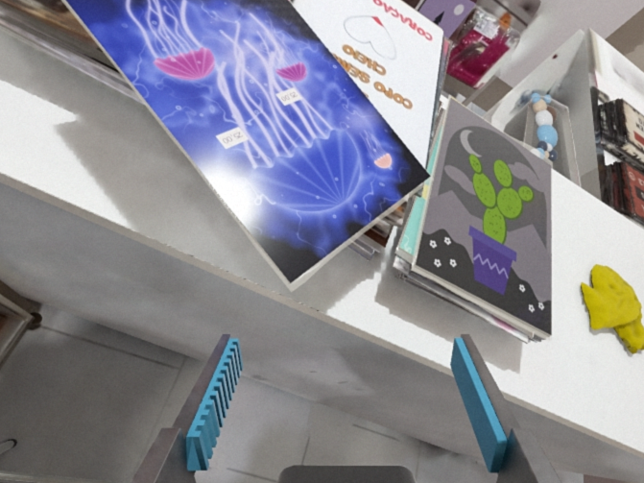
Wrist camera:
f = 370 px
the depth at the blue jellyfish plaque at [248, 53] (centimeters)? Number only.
35.4

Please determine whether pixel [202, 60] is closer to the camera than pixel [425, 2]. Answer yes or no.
Yes.

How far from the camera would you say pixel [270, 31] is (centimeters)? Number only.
37.6

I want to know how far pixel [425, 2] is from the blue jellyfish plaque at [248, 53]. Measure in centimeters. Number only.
167.4

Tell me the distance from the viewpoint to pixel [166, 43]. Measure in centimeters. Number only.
32.4

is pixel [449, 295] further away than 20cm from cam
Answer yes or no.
Yes.

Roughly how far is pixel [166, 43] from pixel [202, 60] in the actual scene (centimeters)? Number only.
3.0

